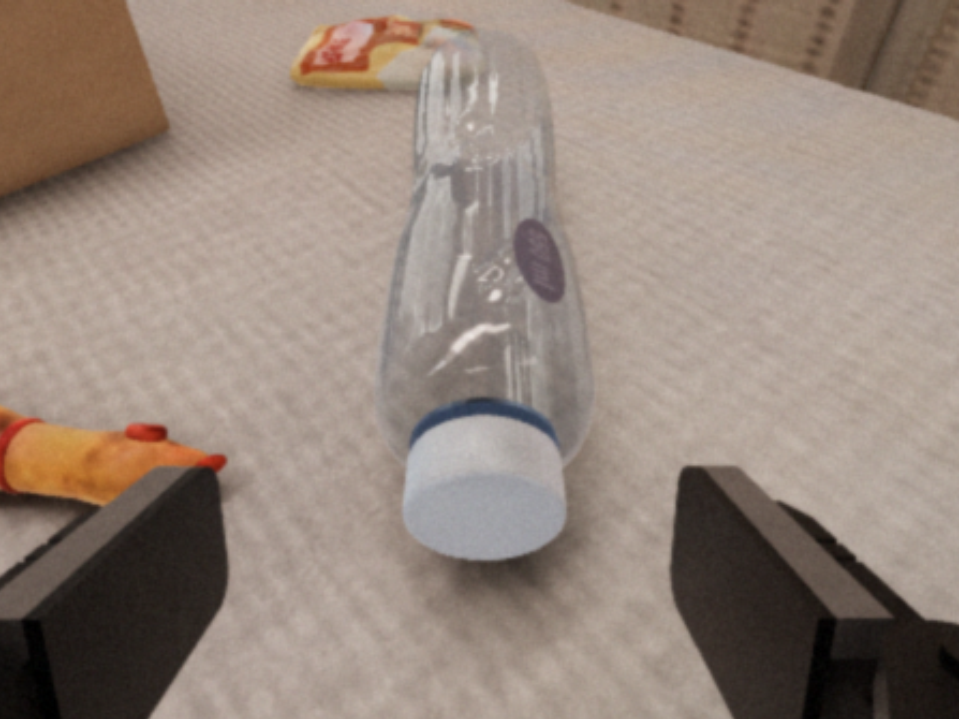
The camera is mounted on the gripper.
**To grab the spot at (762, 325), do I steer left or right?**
right

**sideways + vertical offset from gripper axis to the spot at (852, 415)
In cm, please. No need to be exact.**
right: 12 centimetres / down: 2 centimetres

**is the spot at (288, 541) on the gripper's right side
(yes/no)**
no

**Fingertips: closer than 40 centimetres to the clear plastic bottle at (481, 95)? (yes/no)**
yes

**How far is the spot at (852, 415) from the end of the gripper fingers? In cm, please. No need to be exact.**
16 centimetres

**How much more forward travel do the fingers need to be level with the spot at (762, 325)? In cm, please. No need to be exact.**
14 centimetres

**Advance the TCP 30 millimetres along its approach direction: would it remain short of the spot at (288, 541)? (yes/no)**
yes

